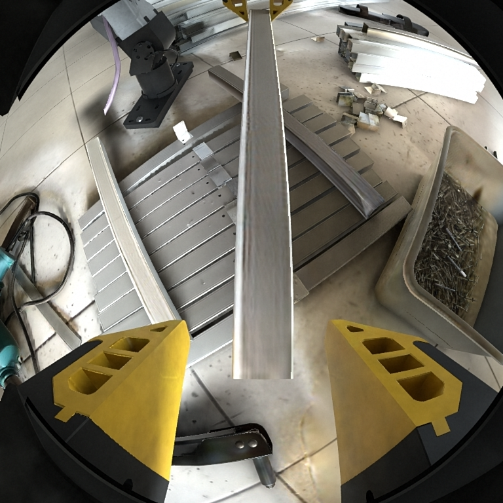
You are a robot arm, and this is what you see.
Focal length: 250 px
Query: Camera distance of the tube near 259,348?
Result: 9.0 cm
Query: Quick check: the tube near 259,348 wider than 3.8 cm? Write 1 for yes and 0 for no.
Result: 0
